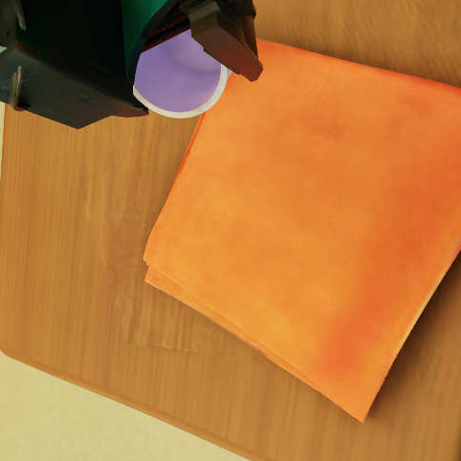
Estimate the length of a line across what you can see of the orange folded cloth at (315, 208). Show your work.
Physical size ~ 14.8 cm
Edges: (240, 339), (396, 71)
Size in the image = sqrt((396 - 240)**2 + (339 - 71)**2) = 310 px
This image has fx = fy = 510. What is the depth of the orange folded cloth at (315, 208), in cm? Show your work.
Distance = focal length * physical size / size in the image = 510 * 14.8 / 310 = 24.3 cm
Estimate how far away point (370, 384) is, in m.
0.229
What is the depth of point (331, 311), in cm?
24.4
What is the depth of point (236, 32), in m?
0.172
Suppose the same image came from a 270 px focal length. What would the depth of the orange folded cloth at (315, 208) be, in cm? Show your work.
Distance = focal length * physical size / size in the image = 270 * 14.8 / 310 = 12.9 cm
